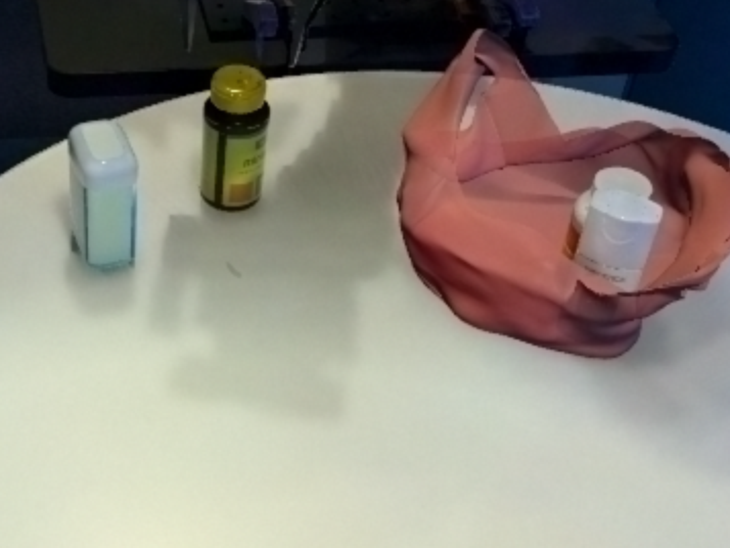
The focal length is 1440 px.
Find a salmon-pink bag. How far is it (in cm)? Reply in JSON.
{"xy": [495, 256], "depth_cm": 98.6}
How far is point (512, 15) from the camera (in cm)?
131.9
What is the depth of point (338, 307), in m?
1.039
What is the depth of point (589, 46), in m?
1.323
